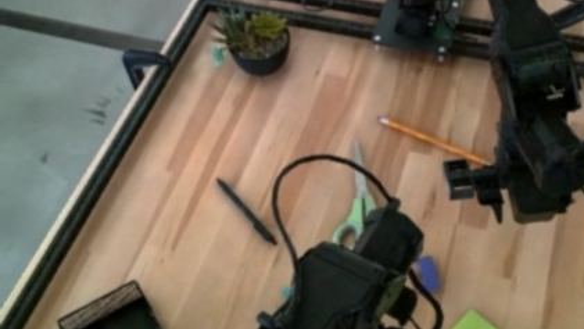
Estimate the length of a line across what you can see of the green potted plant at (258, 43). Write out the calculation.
Actual size ~ 11.4 cm
Opposite edges: (217, 31), (288, 52)
Size in the image = sqrt((288 - 217)**2 + (52 - 31)**2) = 74 px
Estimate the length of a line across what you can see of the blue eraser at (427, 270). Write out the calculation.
Actual size ~ 4.6 cm
Opposite edges: (424, 256), (433, 290)
Size in the image = sqrt((433 - 424)**2 + (290 - 256)**2) = 35 px
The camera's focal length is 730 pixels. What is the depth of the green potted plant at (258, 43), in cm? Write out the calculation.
Distance = focal length * actual size / size in the image = 730 * 11.4 / 74 = 112.5 cm
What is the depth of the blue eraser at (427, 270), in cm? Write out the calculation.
Distance = focal length * actual size / size in the image = 730 * 4.6 / 35 = 95.9 cm
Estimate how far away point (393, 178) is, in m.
1.049
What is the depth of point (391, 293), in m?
0.613
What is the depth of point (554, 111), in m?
0.749
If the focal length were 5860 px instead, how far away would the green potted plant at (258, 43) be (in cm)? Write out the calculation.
Distance = focal length * actual size / size in the image = 5860 * 11.4 / 74 = 902.8 cm
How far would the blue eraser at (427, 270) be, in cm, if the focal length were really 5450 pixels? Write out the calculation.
Distance = focal length * actual size / size in the image = 5450 * 4.6 / 35 = 716.3 cm
